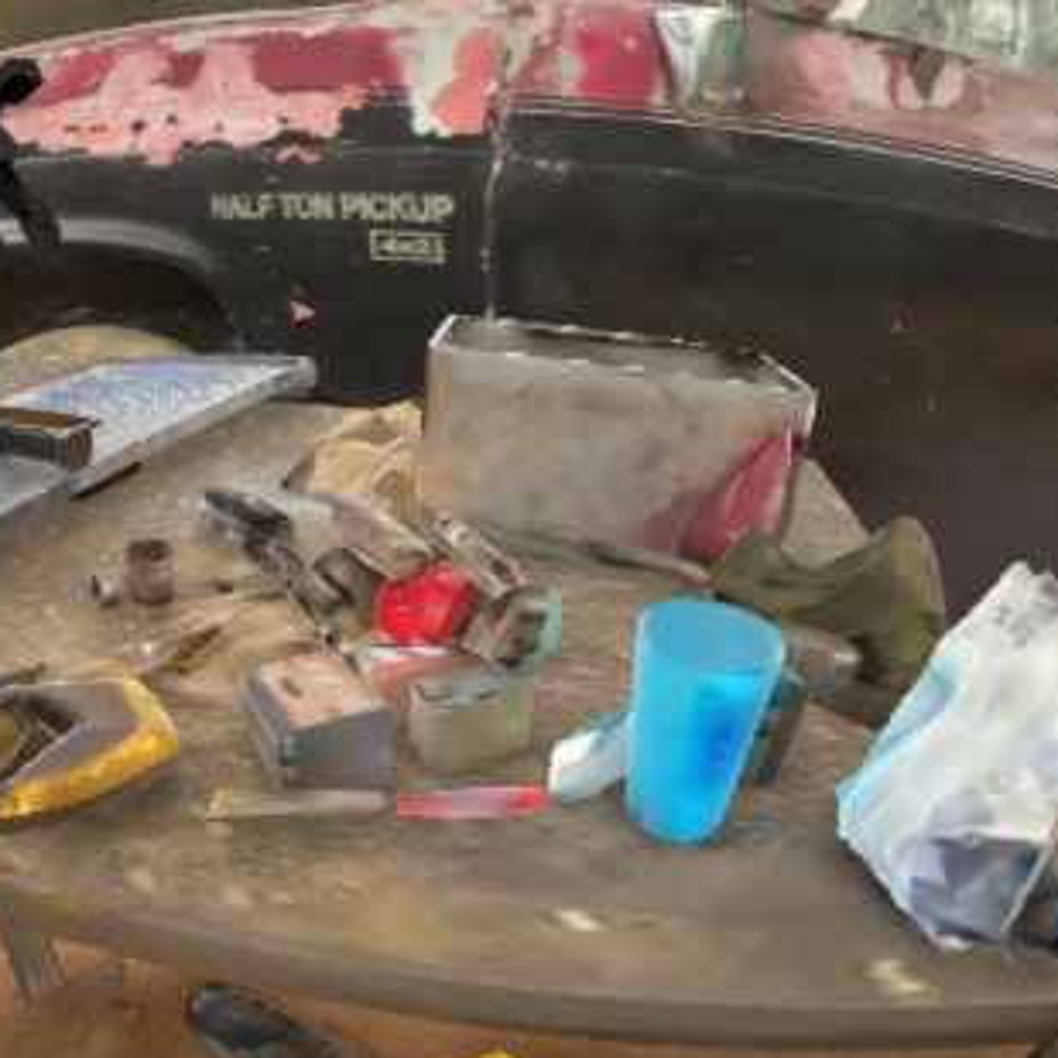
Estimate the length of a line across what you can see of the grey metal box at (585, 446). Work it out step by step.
Actual size ≈ 28.6 cm
Opposite edges: (421, 428), (800, 470)
Size in pixels = √((800 - 421)² + (470 - 428)²) = 381 px
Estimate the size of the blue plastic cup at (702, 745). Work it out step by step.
Actual size ≈ 11.5 cm
Opposite edges: (695, 838), (713, 599)
Size in pixels = √((713 - 695)² + (838 - 599)²) = 240 px
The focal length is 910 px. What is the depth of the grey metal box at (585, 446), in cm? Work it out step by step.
Distance = focal length · actual size / size in pixels = 910 · 28.6 / 381 = 68.3 cm
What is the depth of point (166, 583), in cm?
58.0
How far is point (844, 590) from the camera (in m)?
0.565
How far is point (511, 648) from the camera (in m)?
0.471
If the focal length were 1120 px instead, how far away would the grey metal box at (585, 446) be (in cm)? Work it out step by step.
Distance = focal length · actual size / size in pixels = 1120 · 28.6 / 381 = 84.1 cm
